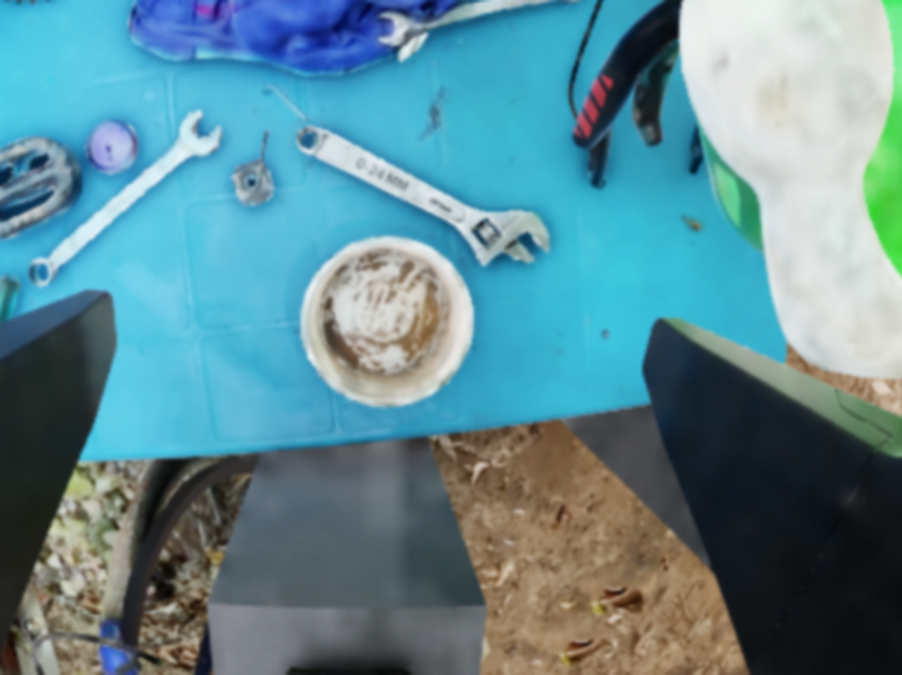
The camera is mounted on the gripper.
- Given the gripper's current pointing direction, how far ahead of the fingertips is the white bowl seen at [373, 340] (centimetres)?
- 34 cm.
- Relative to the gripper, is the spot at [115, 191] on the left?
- Yep.
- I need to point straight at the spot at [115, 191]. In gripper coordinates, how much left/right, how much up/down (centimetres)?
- 18 cm to the left / 9 cm down.
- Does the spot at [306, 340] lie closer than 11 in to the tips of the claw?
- Nope.
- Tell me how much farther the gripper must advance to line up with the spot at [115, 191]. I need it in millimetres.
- 379 mm.
